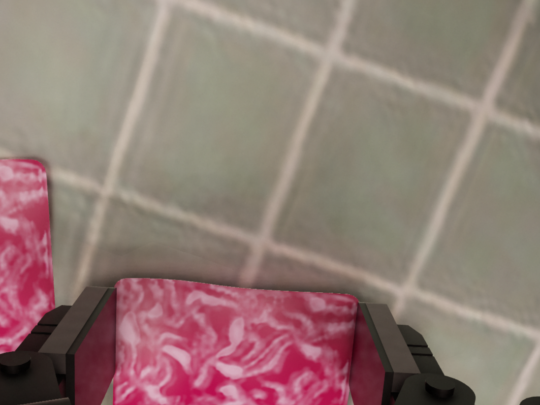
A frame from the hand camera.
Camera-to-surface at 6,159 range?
15.2 cm
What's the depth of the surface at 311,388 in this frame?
15.7 cm
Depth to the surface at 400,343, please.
13.0 cm
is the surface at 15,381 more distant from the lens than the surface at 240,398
no
